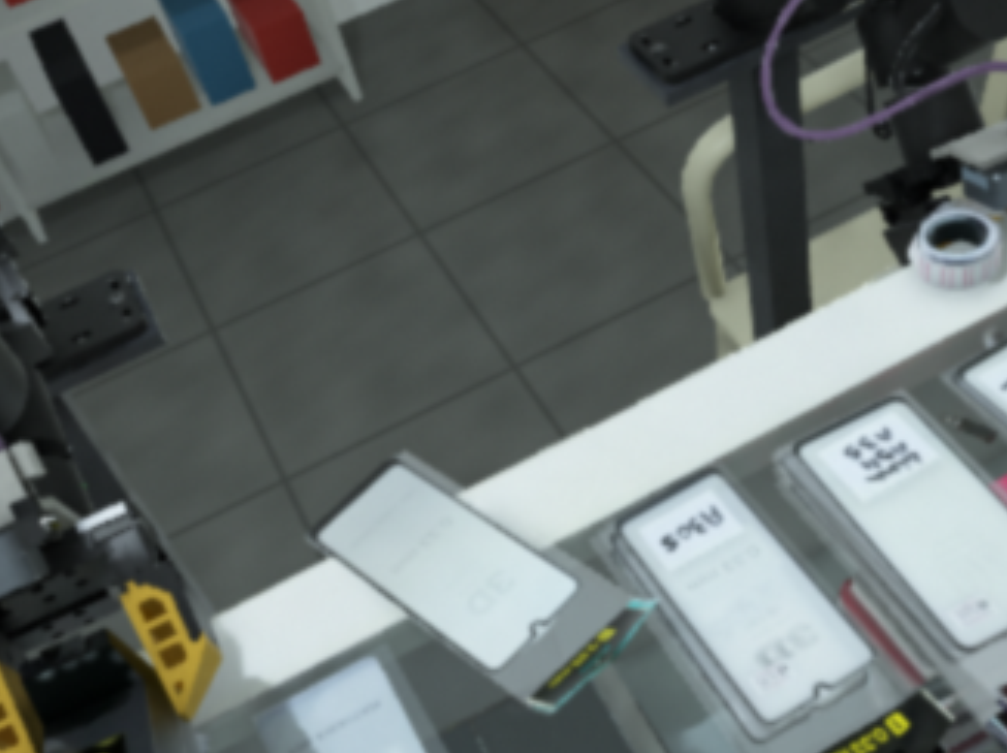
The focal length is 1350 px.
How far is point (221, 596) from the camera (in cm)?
219.5
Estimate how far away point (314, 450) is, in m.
2.37
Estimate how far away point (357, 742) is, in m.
0.71
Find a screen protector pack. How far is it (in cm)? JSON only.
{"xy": [413, 543], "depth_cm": 78.1}
